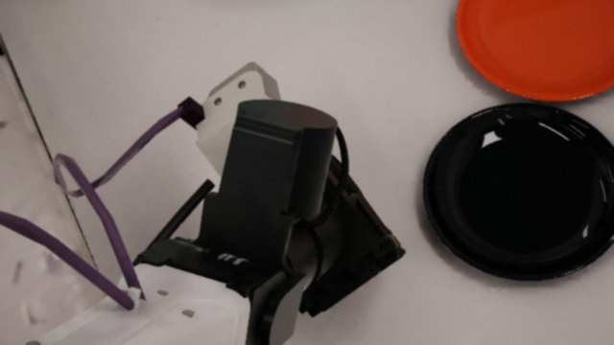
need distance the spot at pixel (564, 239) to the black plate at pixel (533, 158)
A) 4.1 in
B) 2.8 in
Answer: B)
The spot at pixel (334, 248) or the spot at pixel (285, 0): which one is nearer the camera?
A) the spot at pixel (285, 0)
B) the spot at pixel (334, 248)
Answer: B)
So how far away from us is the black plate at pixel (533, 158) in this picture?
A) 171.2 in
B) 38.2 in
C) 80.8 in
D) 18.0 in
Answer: B)
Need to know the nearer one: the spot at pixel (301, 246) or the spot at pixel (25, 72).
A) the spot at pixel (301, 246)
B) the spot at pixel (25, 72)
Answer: A)
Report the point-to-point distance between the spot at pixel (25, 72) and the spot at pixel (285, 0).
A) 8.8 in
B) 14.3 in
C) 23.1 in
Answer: A)
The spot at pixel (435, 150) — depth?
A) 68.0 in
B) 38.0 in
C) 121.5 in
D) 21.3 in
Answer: B)
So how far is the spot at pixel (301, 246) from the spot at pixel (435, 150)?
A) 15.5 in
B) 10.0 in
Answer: B)
